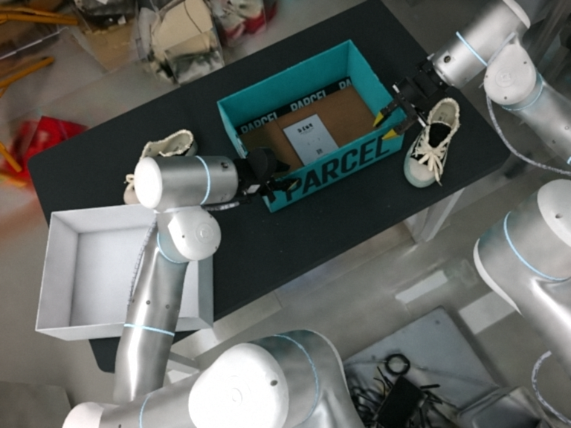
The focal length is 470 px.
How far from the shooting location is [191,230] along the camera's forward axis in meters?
0.912

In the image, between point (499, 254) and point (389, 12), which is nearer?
point (499, 254)

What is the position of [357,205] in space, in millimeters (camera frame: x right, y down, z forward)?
(191, -23, 1256)

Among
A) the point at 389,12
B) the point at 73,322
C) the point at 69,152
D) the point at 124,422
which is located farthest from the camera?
the point at 389,12

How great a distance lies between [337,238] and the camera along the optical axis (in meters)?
1.225

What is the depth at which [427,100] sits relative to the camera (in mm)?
1082

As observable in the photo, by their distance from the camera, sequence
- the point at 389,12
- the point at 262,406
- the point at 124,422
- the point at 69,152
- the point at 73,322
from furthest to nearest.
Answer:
1. the point at 389,12
2. the point at 69,152
3. the point at 73,322
4. the point at 124,422
5. the point at 262,406

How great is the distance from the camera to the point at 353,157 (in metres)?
1.217

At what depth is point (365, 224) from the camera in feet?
4.047

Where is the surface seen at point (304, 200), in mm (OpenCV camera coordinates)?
(51, -35, 1273)

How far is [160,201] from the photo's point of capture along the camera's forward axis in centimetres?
86.9

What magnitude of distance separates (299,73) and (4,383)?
1333 millimetres

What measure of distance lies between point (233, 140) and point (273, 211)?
0.236 metres

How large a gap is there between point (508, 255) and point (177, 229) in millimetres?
575

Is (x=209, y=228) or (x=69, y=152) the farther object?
(x=69, y=152)

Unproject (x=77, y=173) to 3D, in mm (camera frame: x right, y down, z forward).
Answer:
(-599, -117, 1360)

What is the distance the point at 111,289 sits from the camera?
3.982ft

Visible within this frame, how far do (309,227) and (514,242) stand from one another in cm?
62.7

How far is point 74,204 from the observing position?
1.321 meters

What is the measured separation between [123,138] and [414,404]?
1.274m

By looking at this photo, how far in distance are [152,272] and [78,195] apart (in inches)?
20.58

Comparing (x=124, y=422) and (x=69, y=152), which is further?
(x=69, y=152)

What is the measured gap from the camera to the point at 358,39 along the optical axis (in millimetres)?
1471
